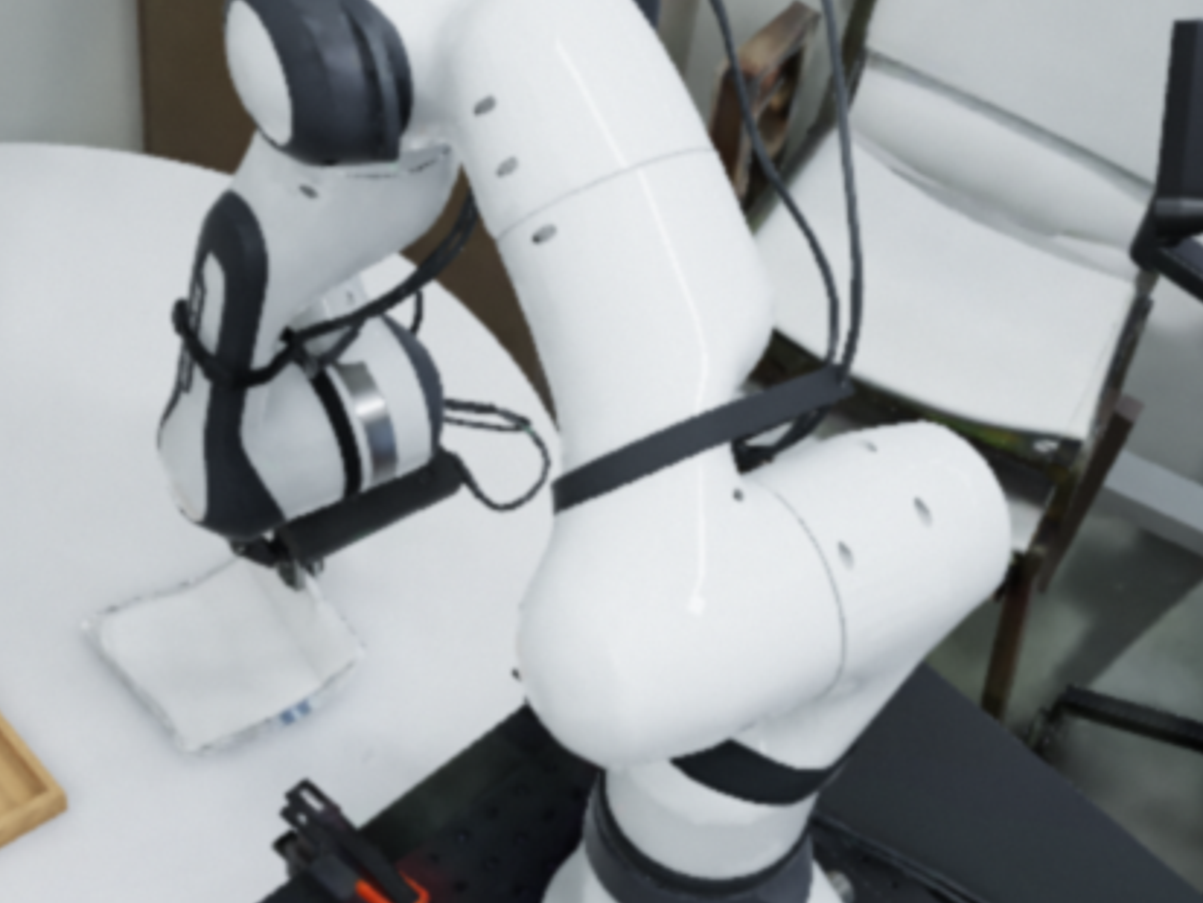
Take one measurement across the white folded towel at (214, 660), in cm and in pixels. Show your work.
Real size ≈ 16.5 cm
Edge pixels: (134, 693), (337, 611)
Size in the image = √((337 − 134)² + (693 − 611)²) = 219 px
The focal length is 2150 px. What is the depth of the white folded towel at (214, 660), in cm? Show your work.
Distance from the camera = focal length × real size ÷ size in the image = 2150 × 16.5 ÷ 219 = 162.0 cm
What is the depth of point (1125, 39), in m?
2.230
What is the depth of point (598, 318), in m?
0.945
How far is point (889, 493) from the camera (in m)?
0.983
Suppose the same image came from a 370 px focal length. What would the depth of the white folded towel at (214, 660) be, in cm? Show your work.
Distance from the camera = focal length × real size ÷ size in the image = 370 × 16.5 ÷ 219 = 27.9 cm
